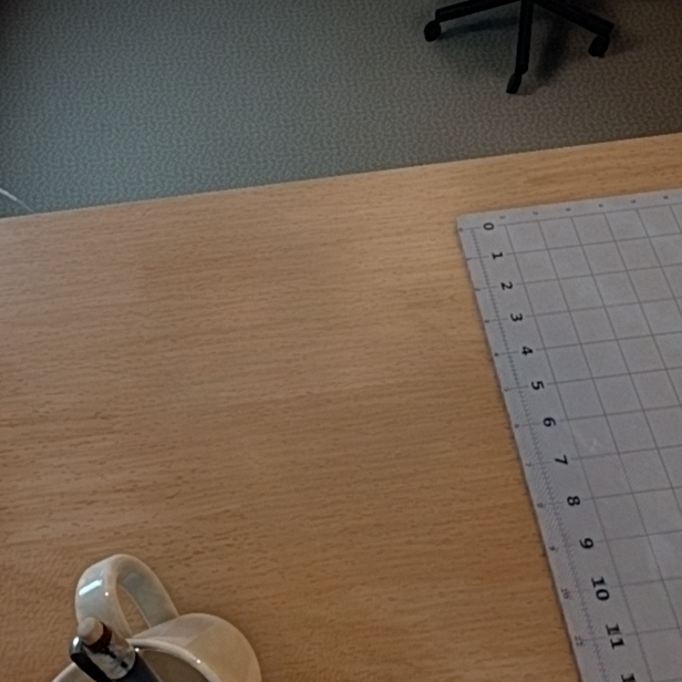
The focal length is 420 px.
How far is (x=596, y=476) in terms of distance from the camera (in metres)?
0.287

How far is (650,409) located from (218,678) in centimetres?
31.2

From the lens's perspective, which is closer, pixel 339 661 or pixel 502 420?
pixel 339 661

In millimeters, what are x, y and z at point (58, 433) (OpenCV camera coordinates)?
(-193, 63, 246)

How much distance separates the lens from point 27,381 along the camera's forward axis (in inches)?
10.11

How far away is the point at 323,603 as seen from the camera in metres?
0.232

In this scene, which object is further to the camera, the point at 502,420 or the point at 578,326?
the point at 578,326

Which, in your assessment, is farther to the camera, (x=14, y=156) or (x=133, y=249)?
(x=14, y=156)

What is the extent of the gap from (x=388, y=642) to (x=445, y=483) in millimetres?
102

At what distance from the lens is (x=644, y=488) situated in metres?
0.288

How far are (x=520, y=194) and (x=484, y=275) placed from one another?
3.25 inches

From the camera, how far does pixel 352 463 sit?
26.9 cm

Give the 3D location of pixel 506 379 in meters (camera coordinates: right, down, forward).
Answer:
(0.107, 0.031, 0.305)

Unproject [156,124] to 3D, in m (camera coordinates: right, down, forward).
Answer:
(-0.679, -0.752, 1.505)

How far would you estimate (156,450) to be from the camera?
0.828 ft

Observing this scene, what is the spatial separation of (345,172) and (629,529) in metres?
1.425

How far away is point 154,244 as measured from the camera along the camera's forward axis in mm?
313

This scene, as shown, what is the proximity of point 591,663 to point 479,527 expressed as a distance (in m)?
0.090

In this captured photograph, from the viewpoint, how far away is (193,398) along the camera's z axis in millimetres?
270

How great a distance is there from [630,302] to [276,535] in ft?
0.976

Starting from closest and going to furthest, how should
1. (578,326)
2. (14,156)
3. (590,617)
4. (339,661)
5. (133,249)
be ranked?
1. (339,661)
2. (590,617)
3. (133,249)
4. (578,326)
5. (14,156)

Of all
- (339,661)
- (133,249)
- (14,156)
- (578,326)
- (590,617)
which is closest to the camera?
(339,661)

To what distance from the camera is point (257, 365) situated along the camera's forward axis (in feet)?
0.938
